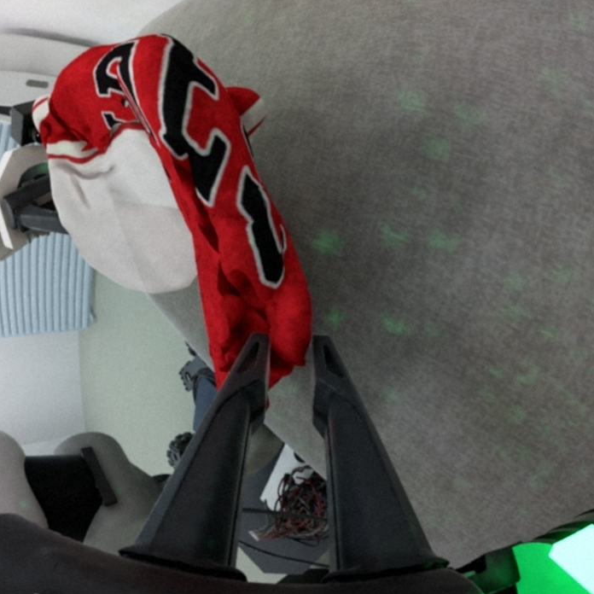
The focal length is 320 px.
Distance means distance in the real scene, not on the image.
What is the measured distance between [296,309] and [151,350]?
1307mm

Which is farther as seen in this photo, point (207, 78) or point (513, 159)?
point (513, 159)

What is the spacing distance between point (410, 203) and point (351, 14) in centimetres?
12.9

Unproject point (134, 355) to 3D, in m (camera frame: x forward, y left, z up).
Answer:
(1.379, 0.776, -0.281)

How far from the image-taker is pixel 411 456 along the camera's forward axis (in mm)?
142

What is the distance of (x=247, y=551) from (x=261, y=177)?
36.64 inches

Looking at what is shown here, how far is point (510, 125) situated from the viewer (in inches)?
3.79

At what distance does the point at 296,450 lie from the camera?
0.230m

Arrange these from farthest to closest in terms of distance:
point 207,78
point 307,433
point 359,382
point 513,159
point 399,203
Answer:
point 307,433
point 359,382
point 399,203
point 513,159
point 207,78

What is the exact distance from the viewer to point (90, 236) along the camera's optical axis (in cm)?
17.0

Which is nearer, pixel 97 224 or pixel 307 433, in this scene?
pixel 97 224

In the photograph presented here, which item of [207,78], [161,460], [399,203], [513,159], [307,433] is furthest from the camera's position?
[161,460]

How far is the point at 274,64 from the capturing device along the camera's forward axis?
0.580 feet

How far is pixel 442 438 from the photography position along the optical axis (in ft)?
0.425

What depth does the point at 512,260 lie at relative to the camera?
0.104 meters

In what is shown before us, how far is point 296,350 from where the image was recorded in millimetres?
93

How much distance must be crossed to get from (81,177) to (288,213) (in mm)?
122

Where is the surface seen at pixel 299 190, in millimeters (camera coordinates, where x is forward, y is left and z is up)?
(170, -2, 59)

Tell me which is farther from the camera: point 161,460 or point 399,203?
point 161,460

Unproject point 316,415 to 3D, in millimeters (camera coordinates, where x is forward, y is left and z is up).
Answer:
(83, -5, -32)

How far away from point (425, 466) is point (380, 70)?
0.201 metres

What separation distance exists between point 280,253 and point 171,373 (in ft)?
3.832

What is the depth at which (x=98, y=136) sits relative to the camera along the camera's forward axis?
11.7 centimetres
